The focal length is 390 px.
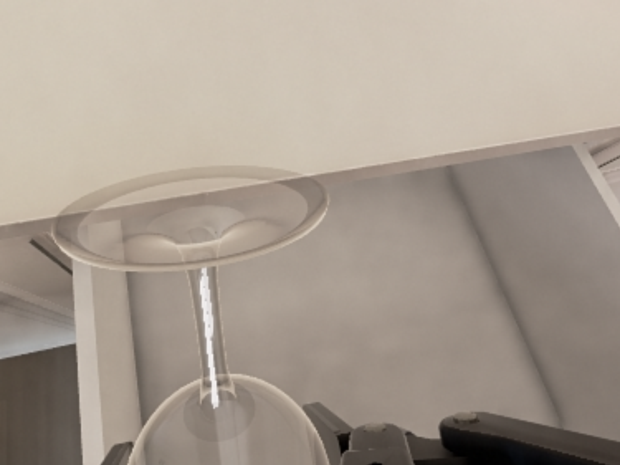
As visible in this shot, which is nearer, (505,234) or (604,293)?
(604,293)

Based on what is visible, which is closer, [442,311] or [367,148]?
[367,148]

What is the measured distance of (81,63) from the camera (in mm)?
174

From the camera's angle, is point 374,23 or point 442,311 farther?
point 442,311

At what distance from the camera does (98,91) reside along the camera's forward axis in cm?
17.2

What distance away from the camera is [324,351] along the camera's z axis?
1.160 feet

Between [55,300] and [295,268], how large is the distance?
226 millimetres

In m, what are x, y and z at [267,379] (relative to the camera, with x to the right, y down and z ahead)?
(-0.043, 0.119, 0.333)

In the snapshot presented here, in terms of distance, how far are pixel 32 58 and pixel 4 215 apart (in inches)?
3.37

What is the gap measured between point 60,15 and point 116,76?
5.2 cm

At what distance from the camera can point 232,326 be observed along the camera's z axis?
13.27 inches

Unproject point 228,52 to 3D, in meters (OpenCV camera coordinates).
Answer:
(-0.047, -0.099, 0.199)

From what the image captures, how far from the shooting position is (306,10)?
8.75 inches

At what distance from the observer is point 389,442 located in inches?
3.43

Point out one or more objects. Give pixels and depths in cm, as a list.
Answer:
- clear wine glass (263, 454): 9.3 cm

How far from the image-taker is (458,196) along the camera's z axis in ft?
1.449

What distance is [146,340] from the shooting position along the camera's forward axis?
1.029ft

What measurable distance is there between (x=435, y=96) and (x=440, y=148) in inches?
1.27
